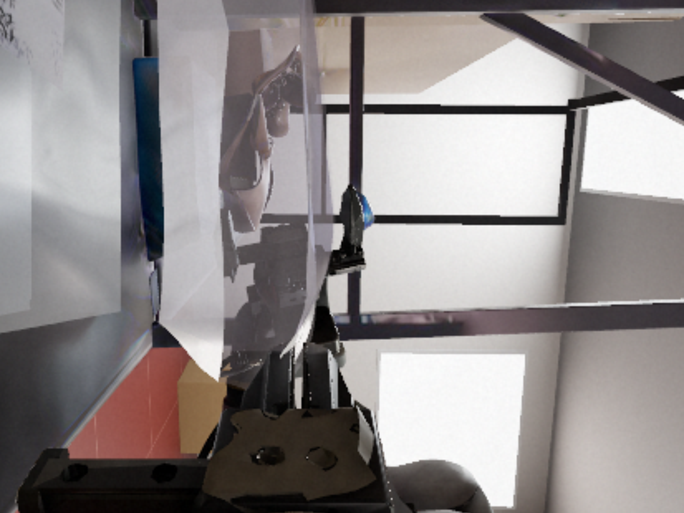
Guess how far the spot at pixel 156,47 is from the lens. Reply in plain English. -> From the viewpoint of this photo, the spot at pixel 156,47 is 62.4 centimeters away.
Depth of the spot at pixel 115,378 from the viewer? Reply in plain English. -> The distance between the lens and the spot at pixel 115,378 is 49.7 centimeters.
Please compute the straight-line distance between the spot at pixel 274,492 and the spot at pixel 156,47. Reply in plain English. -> From the spot at pixel 274,492 to the spot at pixel 156,47 it is 63.7 centimeters.
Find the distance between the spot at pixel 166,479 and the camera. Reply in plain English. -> The camera sees the spot at pixel 166,479 at a depth of 12.0 centimeters.
